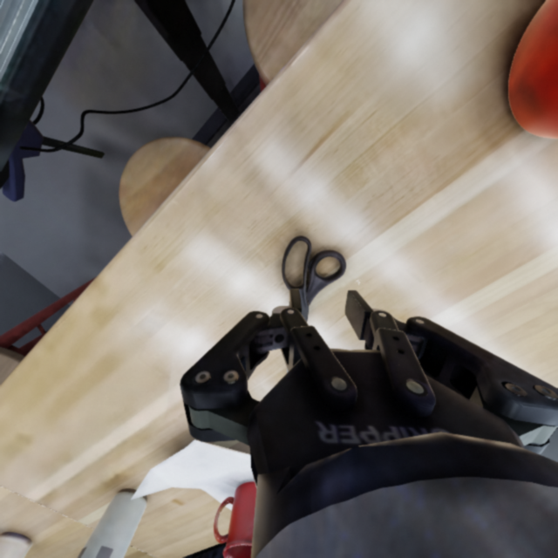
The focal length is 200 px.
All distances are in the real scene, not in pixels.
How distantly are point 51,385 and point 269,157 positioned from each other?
18.53 inches

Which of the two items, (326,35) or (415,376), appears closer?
(415,376)

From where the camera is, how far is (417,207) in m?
0.211

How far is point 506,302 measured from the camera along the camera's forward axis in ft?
0.807

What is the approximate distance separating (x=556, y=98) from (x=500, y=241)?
0.128m

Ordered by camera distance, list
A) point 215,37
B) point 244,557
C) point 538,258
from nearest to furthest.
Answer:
1. point 538,258
2. point 244,557
3. point 215,37

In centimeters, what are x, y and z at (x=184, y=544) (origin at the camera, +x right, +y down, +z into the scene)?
(-23.8, 66.7, 51.2)

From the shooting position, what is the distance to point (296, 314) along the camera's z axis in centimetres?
11.8

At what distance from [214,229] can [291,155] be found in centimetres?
11.0

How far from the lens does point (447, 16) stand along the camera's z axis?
0.524 ft

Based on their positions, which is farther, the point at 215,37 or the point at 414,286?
the point at 215,37

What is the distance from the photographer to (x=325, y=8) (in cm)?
38.4

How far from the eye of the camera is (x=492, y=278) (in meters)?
0.236

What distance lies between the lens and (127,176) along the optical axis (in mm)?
499

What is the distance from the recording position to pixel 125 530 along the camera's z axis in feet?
1.239

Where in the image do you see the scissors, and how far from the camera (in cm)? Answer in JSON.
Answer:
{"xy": [310, 293], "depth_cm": 23.7}

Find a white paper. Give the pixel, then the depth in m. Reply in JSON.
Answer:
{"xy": [197, 459], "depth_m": 0.345}

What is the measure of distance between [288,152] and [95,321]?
323 mm

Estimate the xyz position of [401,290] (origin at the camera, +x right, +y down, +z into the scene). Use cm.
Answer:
(14.7, 1.4, 24.5)
